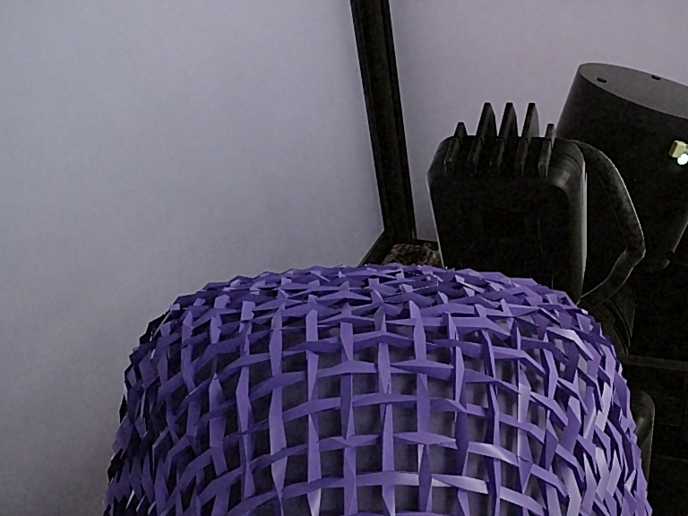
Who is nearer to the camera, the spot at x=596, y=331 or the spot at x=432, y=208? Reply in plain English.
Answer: The closer one is the spot at x=596, y=331.
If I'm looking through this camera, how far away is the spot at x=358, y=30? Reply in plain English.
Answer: 34 inches from the camera.
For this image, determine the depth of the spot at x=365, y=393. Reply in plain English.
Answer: 2 inches or so.
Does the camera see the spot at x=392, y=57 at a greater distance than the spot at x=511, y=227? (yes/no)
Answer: yes
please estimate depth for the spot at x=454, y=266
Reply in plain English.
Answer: 8 inches from the camera.
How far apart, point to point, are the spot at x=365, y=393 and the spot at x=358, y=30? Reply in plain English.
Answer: Straight line: 33 inches.
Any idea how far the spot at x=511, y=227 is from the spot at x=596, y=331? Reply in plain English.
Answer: It comes to 6 inches.
